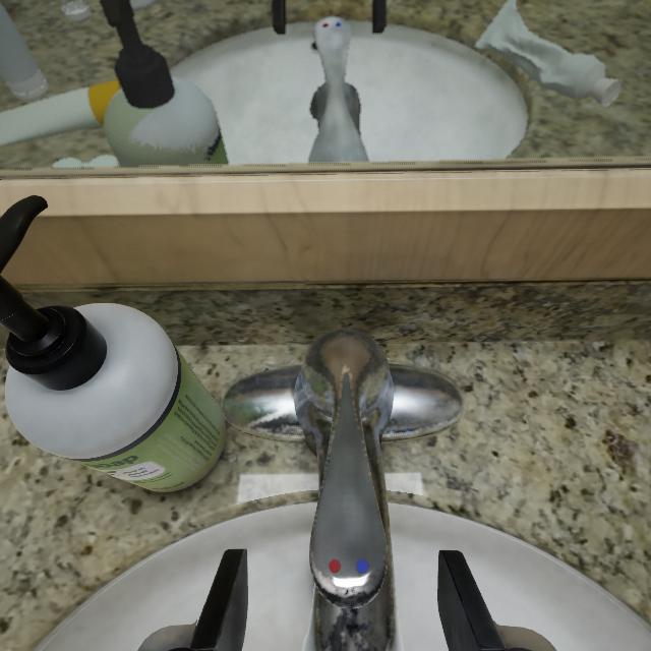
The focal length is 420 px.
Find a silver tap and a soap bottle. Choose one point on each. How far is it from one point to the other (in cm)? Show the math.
Silver tap: at (356, 559), depth ≈ 13.0 cm
Soap bottle: at (97, 422), depth ≈ 15.7 cm
Difference across the image ≈ 10.1 cm
Depth difference = 15.7 - 13.0 = 2.7 cm
Straight-line distance = √(difference across the image² + depth difference²) = √(10.1² + 2.7²) = 10.5 cm
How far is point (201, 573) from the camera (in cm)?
34.5
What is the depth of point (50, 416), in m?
0.155
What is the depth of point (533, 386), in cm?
29.2
